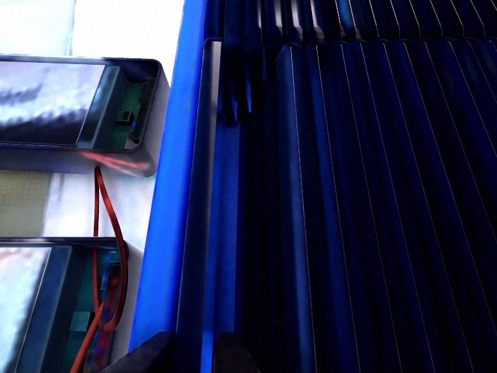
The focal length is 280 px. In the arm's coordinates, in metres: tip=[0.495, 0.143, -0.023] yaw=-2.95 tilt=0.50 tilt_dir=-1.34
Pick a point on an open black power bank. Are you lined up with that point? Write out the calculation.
Open black power bank: pixel (59, 118)
Spot straight below the gripper: (206, 346)
Error right in the picture ≈ -0.093 m
Error up in the picture ≈ 0.107 m
Picture right, in the arm's axes = (cos(yaw), sin(yaw)) = (cos(-2.95), sin(-2.95)) = (-0.982, -0.190)
Picture up, in the arm's axes = (-sin(yaw), cos(yaw)) = (0.190, -0.982)
Move = error right · picture right + error up · picture up = -0.093 · (-0.982, -0.190) + 0.107 · (0.190, -0.982) = (0.112, -0.087) m
Goal = tip + move = (0.495, 0.143) + (0.112, -0.087) = (0.607, 0.056) m
Length of the move = √(0.112² + (-0.087)²) = 0.142 m
Lined up (within 0.02 m)? 0.142 ≥ 0.02, so no
